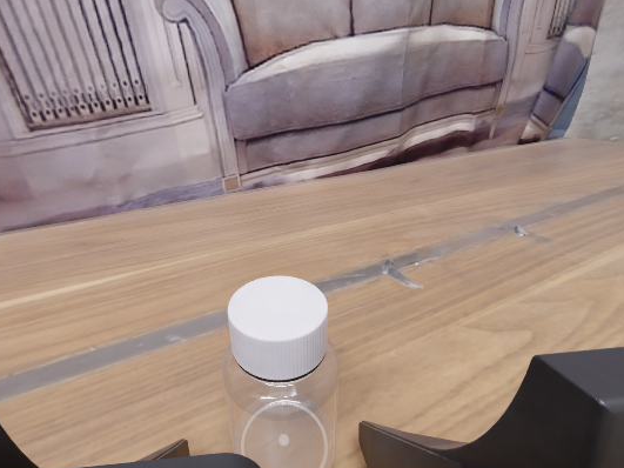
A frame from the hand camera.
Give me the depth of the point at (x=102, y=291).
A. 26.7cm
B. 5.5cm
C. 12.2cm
A
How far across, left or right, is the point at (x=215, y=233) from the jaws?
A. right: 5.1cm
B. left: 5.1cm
B
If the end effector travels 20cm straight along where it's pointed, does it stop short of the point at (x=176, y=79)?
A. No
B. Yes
B
